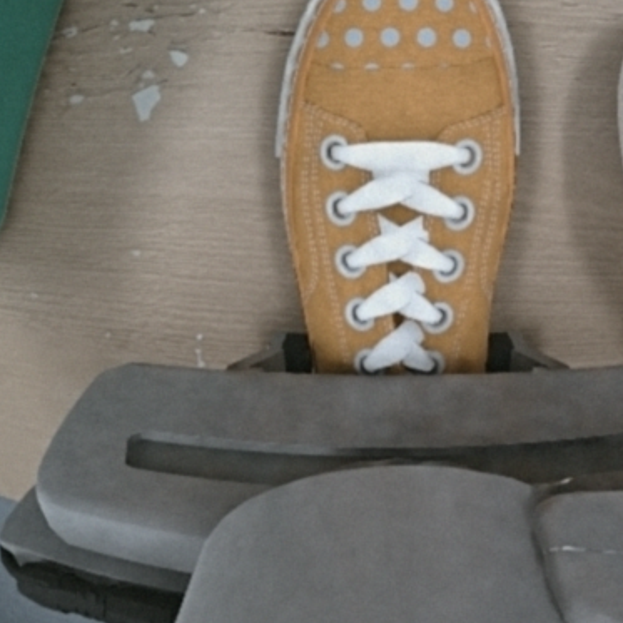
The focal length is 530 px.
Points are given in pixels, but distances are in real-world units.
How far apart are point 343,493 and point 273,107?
16.7 centimetres

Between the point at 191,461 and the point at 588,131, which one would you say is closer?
the point at 191,461

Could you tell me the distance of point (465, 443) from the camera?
130 mm

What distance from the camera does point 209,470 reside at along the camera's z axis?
0.429 ft

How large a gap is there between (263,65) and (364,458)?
0.16m

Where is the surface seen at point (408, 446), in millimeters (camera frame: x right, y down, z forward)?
(24, 35, 132)

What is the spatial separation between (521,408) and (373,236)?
0.07 meters

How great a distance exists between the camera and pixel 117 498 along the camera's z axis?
0.381ft

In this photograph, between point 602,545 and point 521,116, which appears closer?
point 602,545

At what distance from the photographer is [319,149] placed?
0.16 m

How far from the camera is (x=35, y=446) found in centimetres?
31.9

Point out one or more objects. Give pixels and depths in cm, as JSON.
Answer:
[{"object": "shoe", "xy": [395, 91], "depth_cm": 14.8}]

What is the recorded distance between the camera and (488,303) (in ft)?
0.60

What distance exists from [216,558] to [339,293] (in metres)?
0.11

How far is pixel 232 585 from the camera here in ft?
0.25

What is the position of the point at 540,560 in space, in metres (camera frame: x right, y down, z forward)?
(0.032, 0.039, 0.069)

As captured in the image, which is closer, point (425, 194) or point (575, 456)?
point (575, 456)

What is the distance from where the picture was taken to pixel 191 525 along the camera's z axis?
110mm
